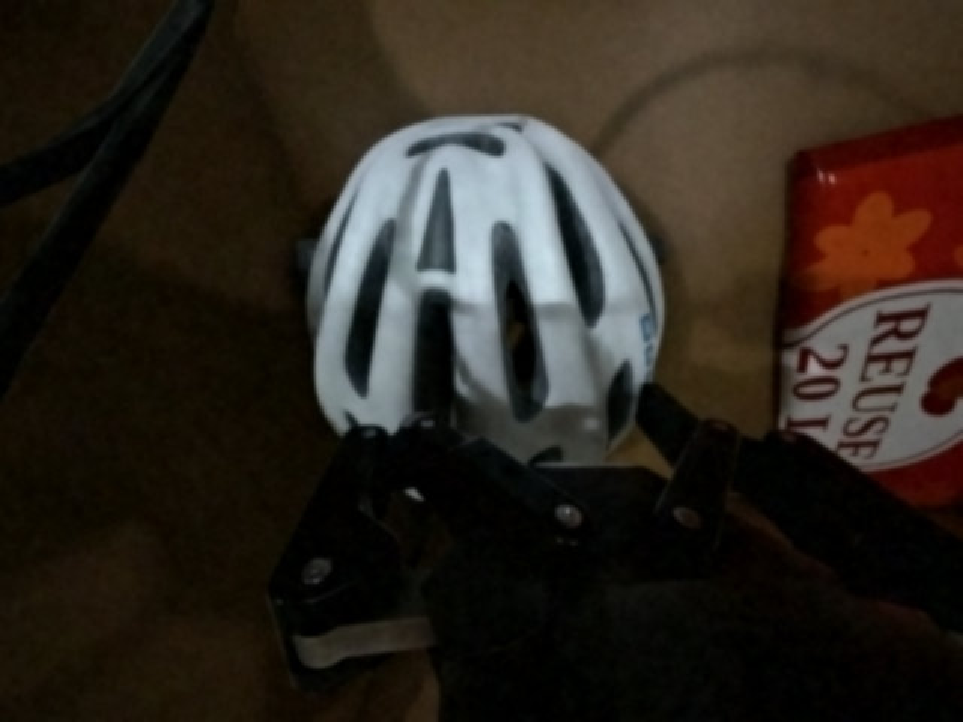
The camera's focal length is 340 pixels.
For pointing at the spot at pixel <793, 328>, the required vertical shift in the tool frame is up.
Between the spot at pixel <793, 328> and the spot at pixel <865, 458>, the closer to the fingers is the spot at pixel <793, 328>.
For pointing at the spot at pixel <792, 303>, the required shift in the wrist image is up.
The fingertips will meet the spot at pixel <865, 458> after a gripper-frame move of 25.9 cm right, 8.4 cm down and 5.5 cm forward.
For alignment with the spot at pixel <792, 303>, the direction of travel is right.
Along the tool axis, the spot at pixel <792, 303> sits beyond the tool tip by 6.2 cm.
